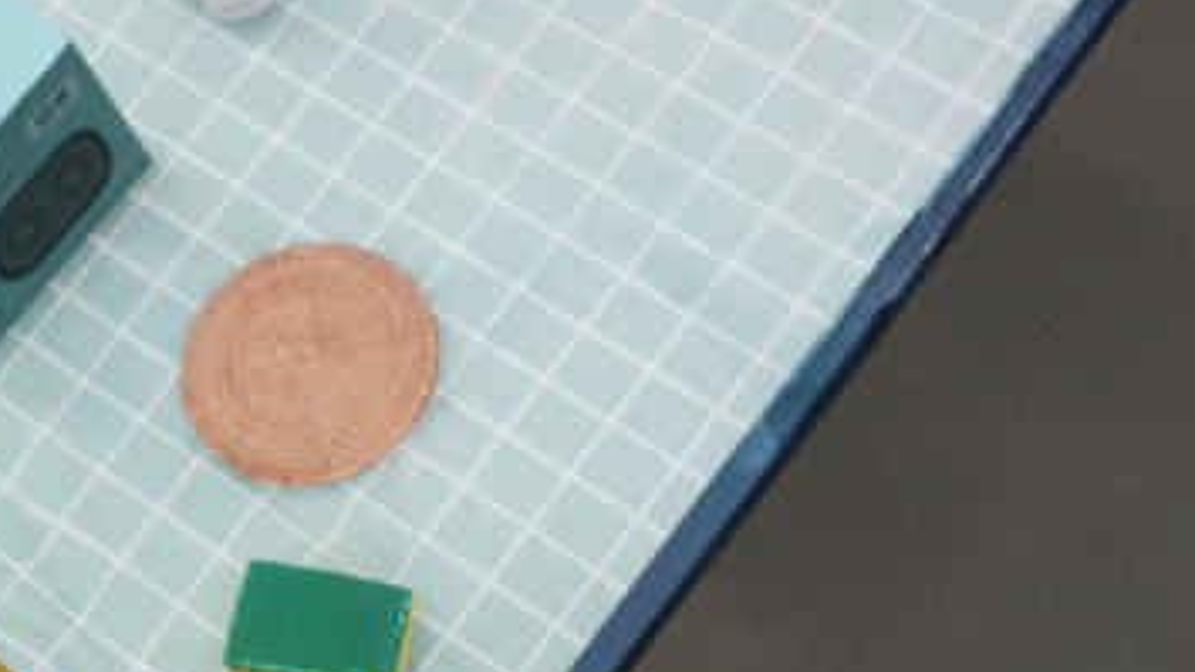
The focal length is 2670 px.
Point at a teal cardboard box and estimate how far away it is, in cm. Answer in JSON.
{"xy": [8, 109], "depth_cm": 152.8}
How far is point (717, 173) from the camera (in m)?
1.563
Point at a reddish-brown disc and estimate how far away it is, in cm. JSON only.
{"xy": [271, 396], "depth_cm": 158.6}
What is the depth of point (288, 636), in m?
1.509
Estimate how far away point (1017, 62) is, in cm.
153.5
